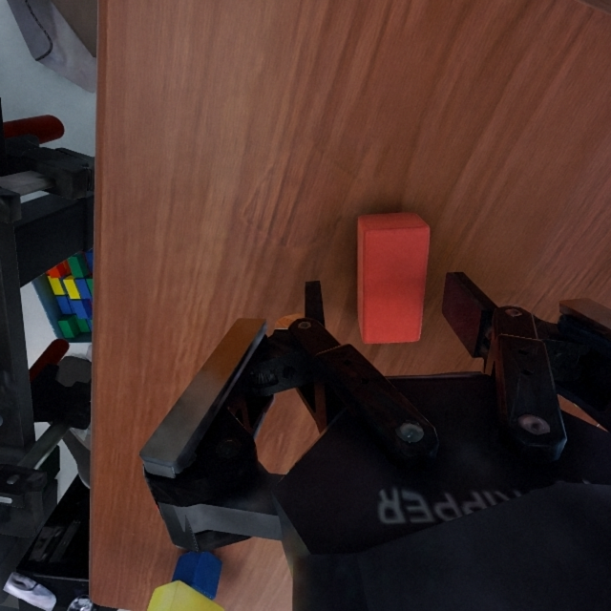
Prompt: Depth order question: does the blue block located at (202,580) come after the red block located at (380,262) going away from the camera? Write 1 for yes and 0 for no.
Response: 1

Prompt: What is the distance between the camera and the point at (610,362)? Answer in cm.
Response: 11.0 centimetres

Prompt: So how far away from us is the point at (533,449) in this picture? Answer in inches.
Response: 2.8 inches

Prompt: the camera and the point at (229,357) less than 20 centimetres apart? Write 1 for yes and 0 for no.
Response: 1

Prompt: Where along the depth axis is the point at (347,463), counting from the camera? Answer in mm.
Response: 77 millimetres

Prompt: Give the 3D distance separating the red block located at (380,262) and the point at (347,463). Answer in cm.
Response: 10.4 centimetres

